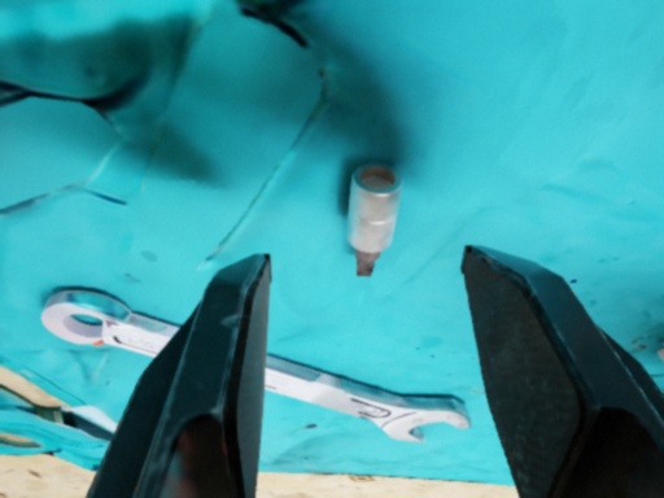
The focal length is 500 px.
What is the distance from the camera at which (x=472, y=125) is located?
0.111 meters

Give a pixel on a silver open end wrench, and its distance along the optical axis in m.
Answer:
[319,389], 0.191 m

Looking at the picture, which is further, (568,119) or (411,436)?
(411,436)

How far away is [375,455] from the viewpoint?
0.857 ft

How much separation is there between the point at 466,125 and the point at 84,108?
0.270 feet

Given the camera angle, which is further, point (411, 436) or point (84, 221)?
point (411, 436)

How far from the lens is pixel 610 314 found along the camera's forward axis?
168 millimetres

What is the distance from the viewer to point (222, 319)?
0.225ft

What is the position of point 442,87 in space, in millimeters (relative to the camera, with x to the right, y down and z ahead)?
(23, -34, 104)

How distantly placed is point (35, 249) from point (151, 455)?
0.361 ft

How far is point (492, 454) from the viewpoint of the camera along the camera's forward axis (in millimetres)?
264

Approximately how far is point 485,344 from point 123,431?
0.204 feet

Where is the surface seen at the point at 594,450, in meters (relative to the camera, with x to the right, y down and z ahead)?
(0.032, 0.024, 0.060)

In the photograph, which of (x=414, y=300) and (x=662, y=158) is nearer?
(x=662, y=158)

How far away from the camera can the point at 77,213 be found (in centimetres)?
12.8

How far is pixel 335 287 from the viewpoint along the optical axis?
15.3 centimetres

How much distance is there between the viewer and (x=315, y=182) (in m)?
0.122
